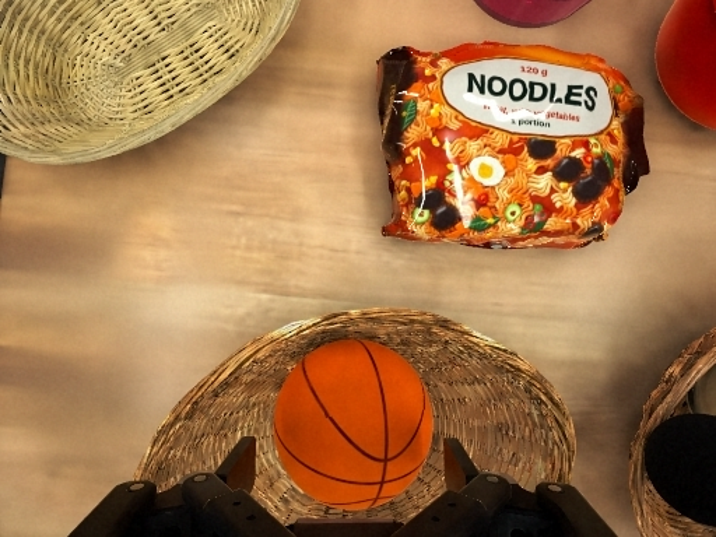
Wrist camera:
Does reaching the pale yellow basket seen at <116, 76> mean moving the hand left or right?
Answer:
left
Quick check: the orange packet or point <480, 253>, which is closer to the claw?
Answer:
point <480, 253>
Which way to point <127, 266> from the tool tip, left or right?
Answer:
left
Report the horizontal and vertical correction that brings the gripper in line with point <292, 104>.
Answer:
left: 1.7 inches / up: 8.2 inches
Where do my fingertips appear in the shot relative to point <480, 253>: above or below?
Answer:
below
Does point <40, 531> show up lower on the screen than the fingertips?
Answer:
yes
